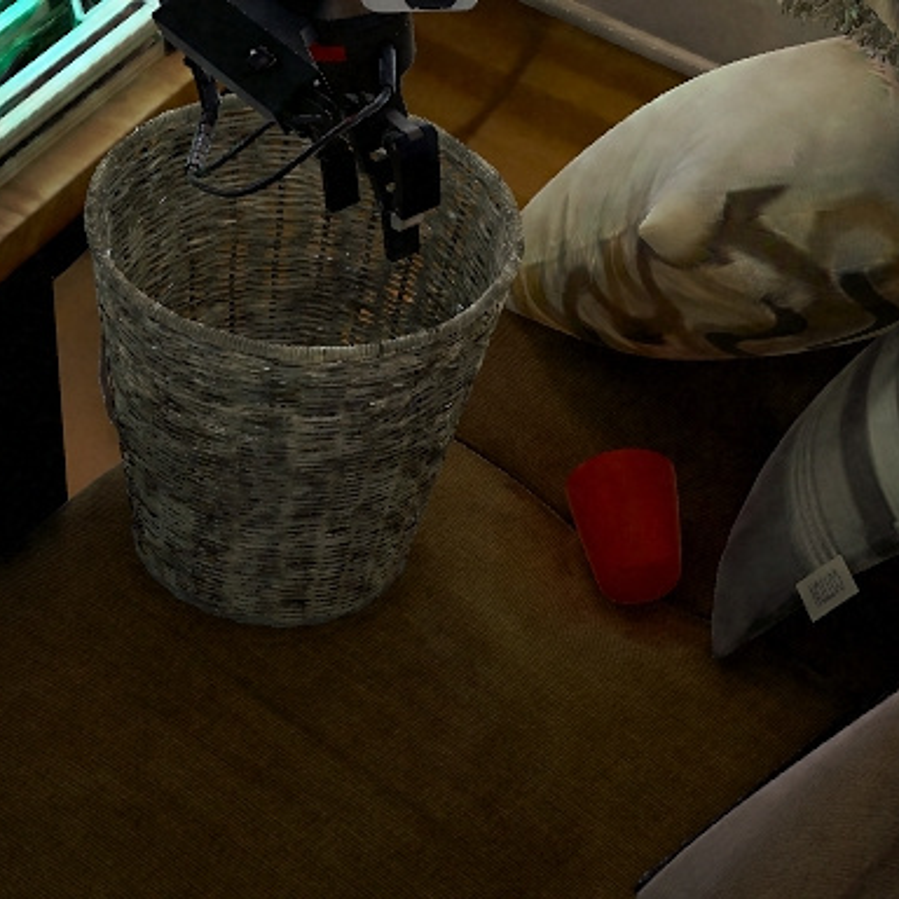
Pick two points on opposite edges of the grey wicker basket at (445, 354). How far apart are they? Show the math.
Physical span ≈ 23.8 cm
Edges: (105, 352), (472, 385)
Span in pixels = √((472 − 105)² + (385 − 352)²) = 368 px
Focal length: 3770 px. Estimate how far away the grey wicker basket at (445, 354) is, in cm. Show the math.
Depth = focal length × physical span ÷ span in pixels = 3770 × 23.8 ÷ 368 = 243.8 cm
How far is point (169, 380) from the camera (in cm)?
236.9
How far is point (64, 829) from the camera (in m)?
2.396
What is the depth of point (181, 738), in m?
2.442
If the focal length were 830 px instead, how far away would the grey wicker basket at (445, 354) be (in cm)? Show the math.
Depth = focal length × physical span ÷ span in pixels = 830 × 23.8 ÷ 368 = 53.7 cm
